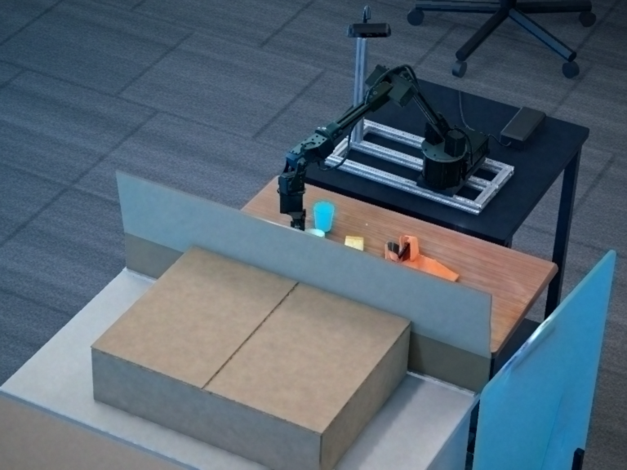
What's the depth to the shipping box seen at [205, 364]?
Estimated at 11.2 ft.
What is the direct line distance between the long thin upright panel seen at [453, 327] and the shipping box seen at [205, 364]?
They're about 1.6 ft apart.
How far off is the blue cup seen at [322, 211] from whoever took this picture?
Around 12.5 ft.
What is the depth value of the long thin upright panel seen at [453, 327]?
Maybe 11.5 ft.
